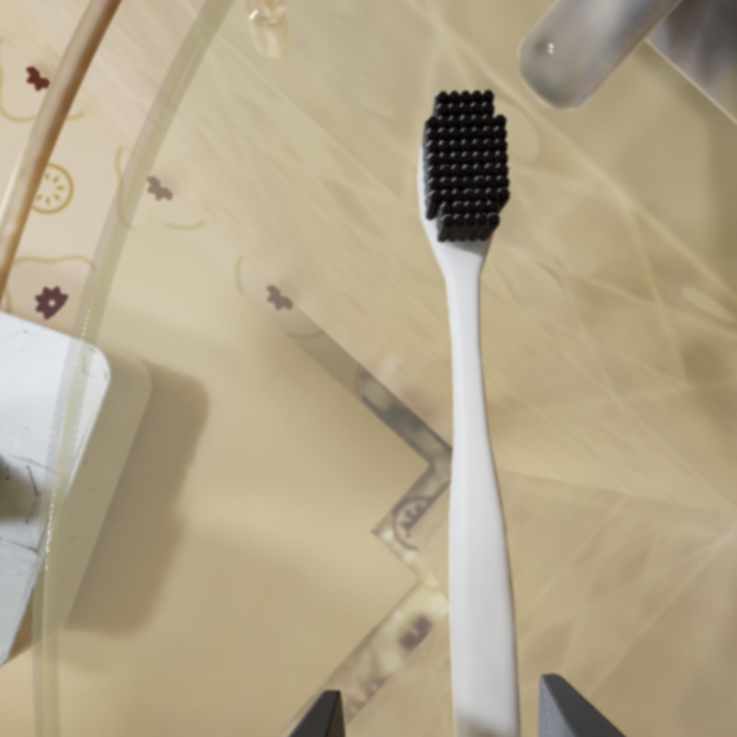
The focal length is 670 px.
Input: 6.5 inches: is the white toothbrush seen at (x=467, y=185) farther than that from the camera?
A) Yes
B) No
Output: B) No
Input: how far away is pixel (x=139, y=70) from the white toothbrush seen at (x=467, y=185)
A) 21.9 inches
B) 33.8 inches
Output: A) 21.9 inches
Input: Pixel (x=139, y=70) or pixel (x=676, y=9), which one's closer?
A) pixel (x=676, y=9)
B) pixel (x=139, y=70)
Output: A) pixel (x=676, y=9)
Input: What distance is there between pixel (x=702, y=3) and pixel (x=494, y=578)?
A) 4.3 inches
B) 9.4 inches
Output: A) 4.3 inches
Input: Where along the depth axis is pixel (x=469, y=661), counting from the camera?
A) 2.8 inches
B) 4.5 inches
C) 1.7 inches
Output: B) 4.5 inches
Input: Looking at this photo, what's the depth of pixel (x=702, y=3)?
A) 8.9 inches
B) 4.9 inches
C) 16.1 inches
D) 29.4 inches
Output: B) 4.9 inches
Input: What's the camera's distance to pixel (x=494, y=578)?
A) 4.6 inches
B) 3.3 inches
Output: A) 4.6 inches
